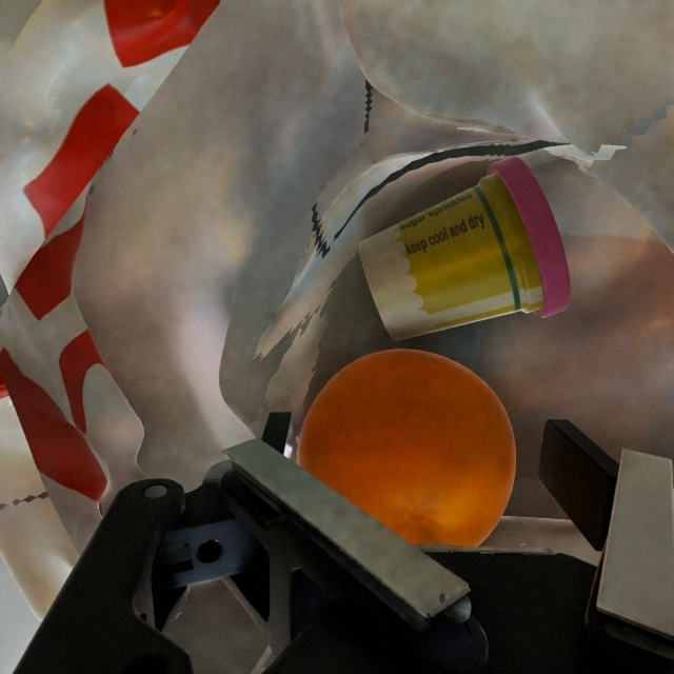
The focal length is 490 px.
Please give distance of the surface at (575, 565) from the surface at (435, 228).
Answer: Approximately 9.6 centimetres
Which object has the greater depth, the surface at (42, 448) or the small tub near (423, 260)?
Answer: The small tub near (423, 260)
Could you estimate how far the surface at (641, 169) is from the camera?
Answer: Approximately 10.6 centimetres
